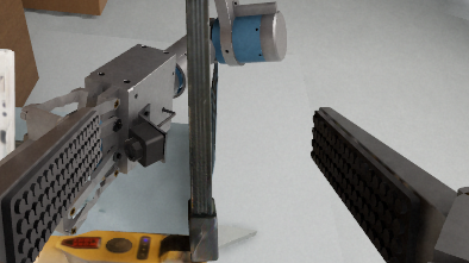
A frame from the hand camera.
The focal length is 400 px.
Prompt: side-to-side offset of the spot at pixel (x=110, y=233) from fingertips
Response: Left by 52mm.

Prompt: Is 300mm more than the distance from the fingertips to the spot at pixel (x=112, y=132)?
Response: Yes.

Prompt: How far is the spot at pixel (x=110, y=233) from where the picture was taken?
Response: About 218mm.

